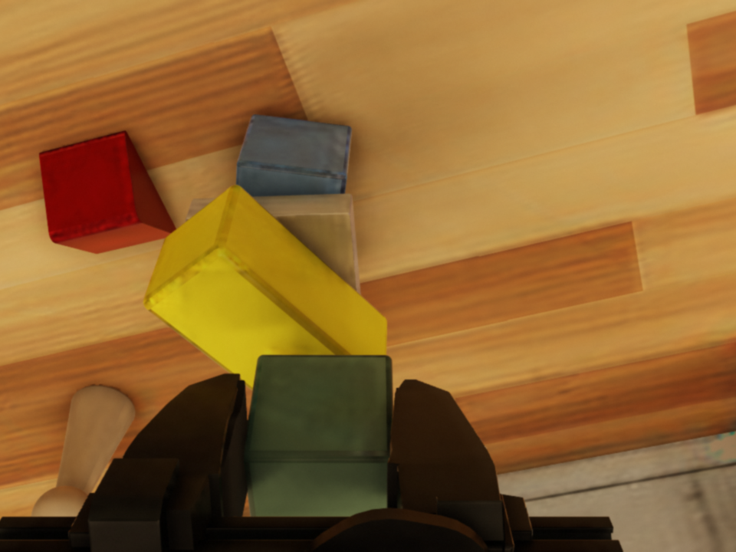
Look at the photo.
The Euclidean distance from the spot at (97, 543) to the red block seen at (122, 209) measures 14.3cm.
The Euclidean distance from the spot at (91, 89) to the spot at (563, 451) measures 21.6cm.
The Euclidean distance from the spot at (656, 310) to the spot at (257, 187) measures 14.5cm.
